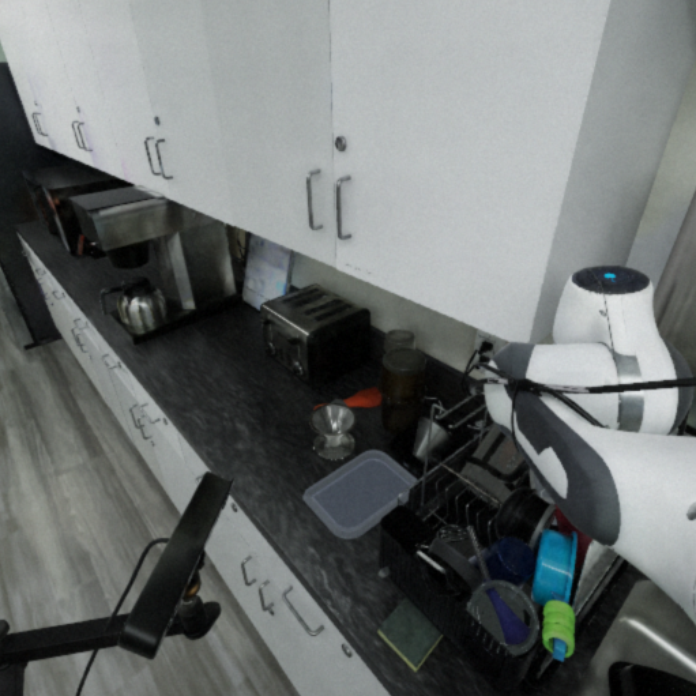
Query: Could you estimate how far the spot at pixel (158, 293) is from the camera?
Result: about 1.545 m
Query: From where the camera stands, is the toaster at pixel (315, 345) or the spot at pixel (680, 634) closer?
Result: the spot at pixel (680, 634)
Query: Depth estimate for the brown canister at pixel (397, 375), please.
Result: about 1.014 m
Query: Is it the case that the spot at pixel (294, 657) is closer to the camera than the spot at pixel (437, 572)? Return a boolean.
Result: false
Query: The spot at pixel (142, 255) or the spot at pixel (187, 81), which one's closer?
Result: the spot at pixel (187, 81)
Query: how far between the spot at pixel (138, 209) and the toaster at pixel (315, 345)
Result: about 0.721 m
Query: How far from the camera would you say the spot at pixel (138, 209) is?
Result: about 1.333 m
